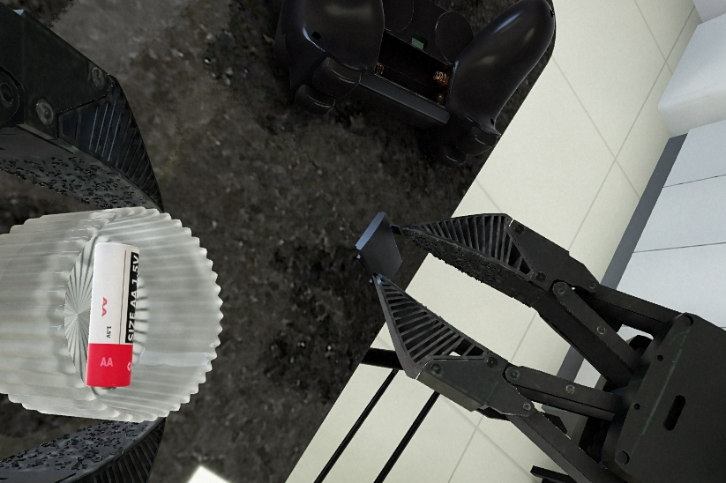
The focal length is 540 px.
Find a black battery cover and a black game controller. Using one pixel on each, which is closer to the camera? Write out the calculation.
Black battery cover: pixel (385, 249), depth ≈ 26.6 cm
Black game controller: pixel (422, 77), depth ≈ 30.2 cm
Compare the depths: 26.6 < 30.2
Answer: black battery cover
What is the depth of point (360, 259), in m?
0.254
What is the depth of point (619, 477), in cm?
23.6
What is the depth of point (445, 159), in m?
0.322
